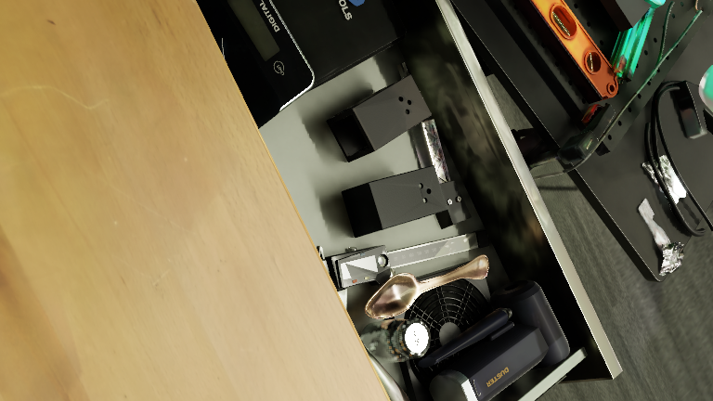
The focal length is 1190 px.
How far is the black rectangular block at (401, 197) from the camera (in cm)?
114.0
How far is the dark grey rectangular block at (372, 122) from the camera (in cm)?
114.0
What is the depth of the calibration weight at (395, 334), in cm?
107.7
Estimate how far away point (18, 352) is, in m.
0.741
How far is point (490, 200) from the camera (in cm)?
117.7
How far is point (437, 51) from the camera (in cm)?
114.3
